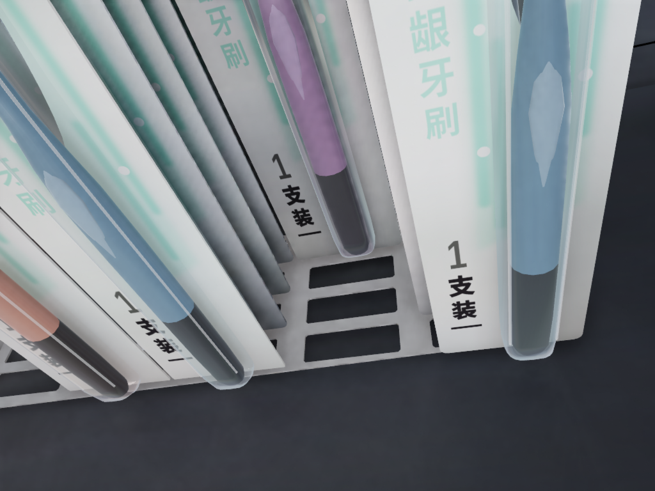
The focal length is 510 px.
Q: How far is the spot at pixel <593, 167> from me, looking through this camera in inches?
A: 5.2in
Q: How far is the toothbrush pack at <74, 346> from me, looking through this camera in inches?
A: 7.4in
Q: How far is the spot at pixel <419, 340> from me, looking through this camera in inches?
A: 8.1in
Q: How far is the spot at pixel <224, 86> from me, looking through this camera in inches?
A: 7.2in
